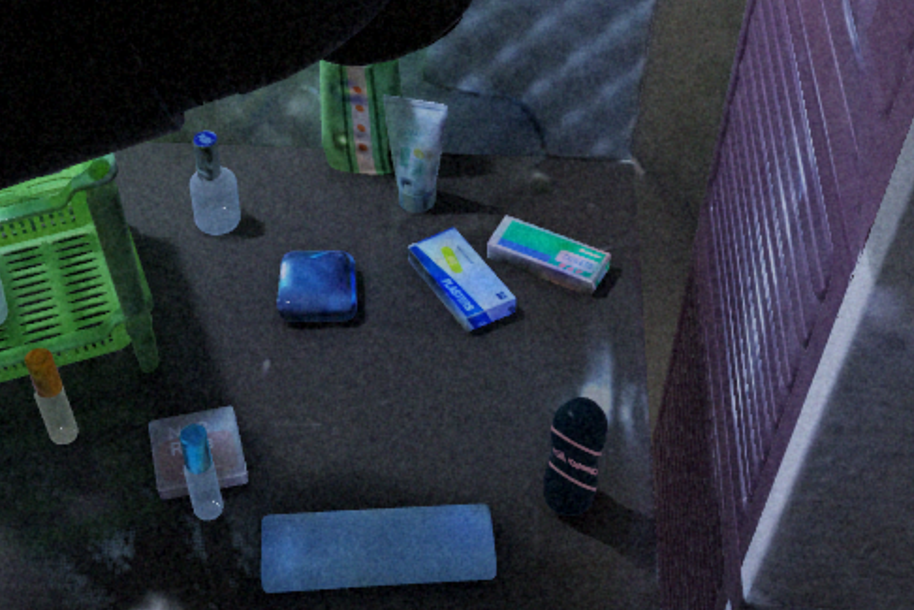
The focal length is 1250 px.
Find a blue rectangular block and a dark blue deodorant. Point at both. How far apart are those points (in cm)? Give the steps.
Blue rectangular block: pixel (326, 539), depth ≈ 90.0 cm
Dark blue deodorant: pixel (576, 481), depth ≈ 89.8 cm
Offset across the image ≈ 18.5 cm
Depth offset = 90.0 − 89.8 = 0.2 cm
Distance = √(offset across the image² + depth offset²) = √(18.5² + 0.2²) = 18.5 cm
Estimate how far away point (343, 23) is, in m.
0.41
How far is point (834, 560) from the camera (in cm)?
87.0
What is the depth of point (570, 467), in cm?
88.6
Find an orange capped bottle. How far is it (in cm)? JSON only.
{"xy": [51, 407], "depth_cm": 93.0}
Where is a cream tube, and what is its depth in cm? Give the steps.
Pixel: (414, 142)
Edges: (389, 143), (441, 150)
Apparent span = √((441 − 389)² + (150 − 143)²) = 52 px
Actual span ≈ 4.7 cm
Distance from the camera = focal length × actual span / apparent span = 1250 × 4.7 / 52 = 113.0 cm
